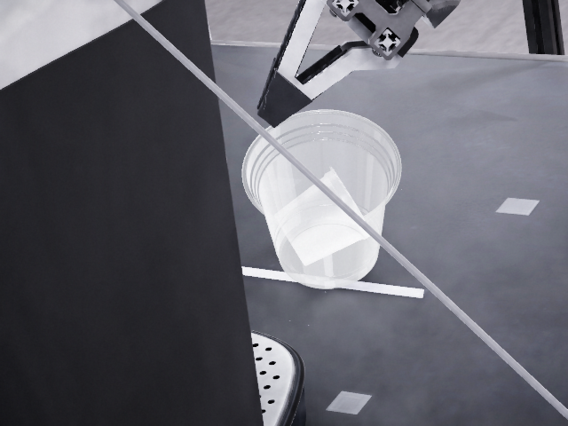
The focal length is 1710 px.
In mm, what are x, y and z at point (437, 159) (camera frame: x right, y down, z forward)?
(101, -35, 1120)

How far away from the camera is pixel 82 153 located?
2.007 ft

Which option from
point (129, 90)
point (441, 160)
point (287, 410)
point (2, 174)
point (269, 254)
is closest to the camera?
point (2, 174)

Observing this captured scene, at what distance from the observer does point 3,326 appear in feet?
1.96

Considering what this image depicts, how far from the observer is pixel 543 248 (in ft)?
3.24

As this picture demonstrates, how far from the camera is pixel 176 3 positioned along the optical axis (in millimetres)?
654

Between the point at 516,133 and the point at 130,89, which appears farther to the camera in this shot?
the point at 516,133

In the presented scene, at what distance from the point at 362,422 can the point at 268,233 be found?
23.2 centimetres

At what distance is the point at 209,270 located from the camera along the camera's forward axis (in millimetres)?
701

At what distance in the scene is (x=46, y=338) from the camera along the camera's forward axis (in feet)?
2.01

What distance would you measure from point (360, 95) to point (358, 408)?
1.340ft

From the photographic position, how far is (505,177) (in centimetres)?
107.9

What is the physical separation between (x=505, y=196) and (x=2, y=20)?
1.770ft

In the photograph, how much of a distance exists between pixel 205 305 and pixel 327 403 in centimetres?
20.1

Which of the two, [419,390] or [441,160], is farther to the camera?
[441,160]

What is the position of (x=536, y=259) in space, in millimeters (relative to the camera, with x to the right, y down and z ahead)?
(144, 27, 978)

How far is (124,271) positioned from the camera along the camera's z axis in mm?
645

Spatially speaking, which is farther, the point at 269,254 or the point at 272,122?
the point at 269,254

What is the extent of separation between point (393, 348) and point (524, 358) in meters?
0.07

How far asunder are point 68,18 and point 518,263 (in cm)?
44.7

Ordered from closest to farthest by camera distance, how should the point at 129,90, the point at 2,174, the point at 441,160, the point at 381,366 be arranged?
the point at 2,174 < the point at 129,90 < the point at 381,366 < the point at 441,160

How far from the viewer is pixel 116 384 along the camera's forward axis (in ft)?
2.14

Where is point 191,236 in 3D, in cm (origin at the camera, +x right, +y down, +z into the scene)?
(-3.7, 0.9, 68.3)
